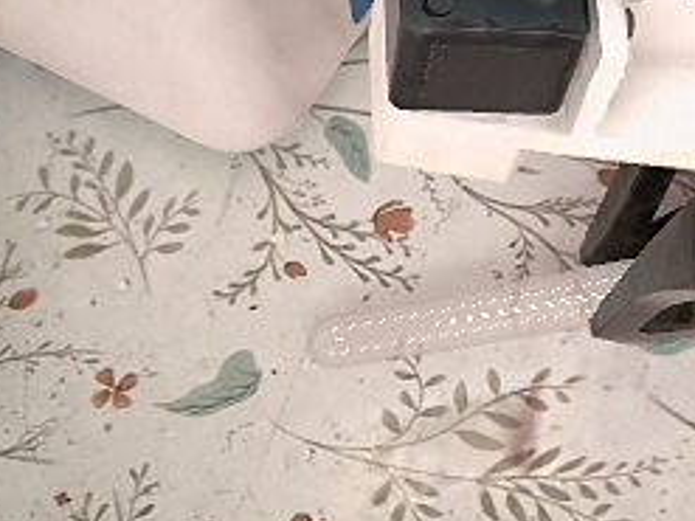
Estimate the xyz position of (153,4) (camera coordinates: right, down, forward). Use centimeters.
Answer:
(-4.3, -5.7, 33.2)

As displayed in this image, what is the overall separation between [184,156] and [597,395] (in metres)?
0.138

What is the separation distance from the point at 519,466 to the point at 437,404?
2.8cm

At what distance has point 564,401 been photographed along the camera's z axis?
1.241 feet

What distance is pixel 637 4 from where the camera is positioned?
0.239m

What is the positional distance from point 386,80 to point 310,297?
162 millimetres

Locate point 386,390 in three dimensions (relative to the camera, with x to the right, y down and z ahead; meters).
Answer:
(0.011, 0.035, 0.387)

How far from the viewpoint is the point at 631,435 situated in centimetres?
37.2

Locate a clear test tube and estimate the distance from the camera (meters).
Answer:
(566, 305), 0.347 meters

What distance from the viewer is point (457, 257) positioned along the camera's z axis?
15.72 inches

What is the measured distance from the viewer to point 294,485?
14.98 inches

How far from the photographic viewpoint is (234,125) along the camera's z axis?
1.294 ft

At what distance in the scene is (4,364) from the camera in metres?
0.406

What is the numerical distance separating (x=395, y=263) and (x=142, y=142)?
8.4 centimetres

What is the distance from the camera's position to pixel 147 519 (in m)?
0.383
